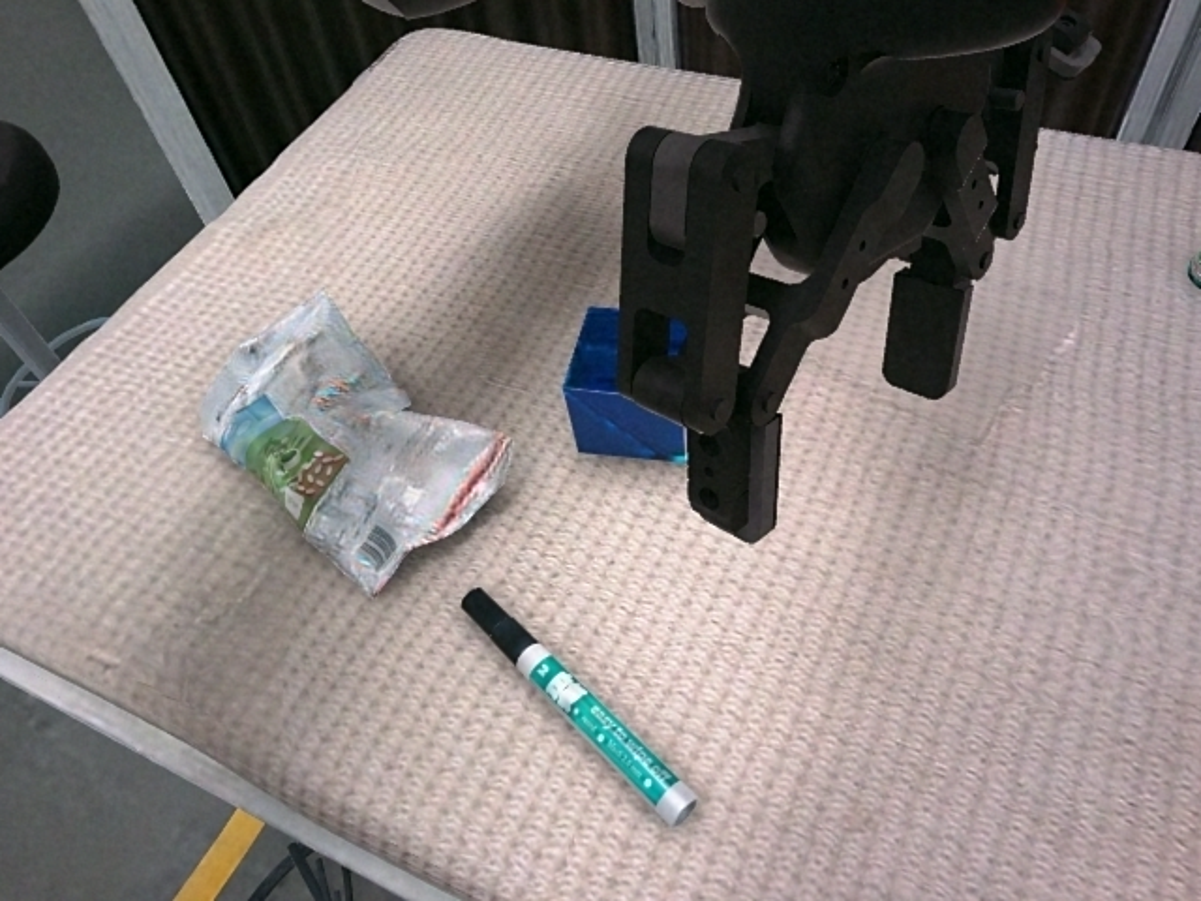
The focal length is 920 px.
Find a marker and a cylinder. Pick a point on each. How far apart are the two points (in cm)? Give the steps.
Marker: at (603, 731), depth ≈ 40.2 cm
Cylinder: at (501, 627), depth ≈ 43.8 cm
Offset across the image ≈ 6.1 cm
Depth offset = 43.8 - 40.2 = 3.6 cm
Straight-line distance = √(offset across the image² + depth offset²) = √(6.1² + 3.6²) = 7.1 cm
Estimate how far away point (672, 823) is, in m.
0.380
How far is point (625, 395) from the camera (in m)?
0.205
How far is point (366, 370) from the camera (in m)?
0.542
